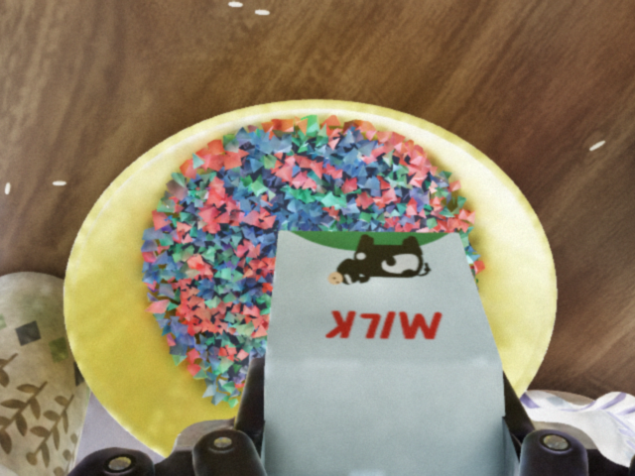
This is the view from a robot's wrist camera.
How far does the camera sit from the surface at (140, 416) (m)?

Around 0.272 m.

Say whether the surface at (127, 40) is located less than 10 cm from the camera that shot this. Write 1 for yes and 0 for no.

0

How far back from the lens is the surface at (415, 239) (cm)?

That's 18.5 cm.

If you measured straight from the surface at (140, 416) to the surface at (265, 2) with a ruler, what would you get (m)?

Just about 0.171 m.

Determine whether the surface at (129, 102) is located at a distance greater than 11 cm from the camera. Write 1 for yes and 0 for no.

1

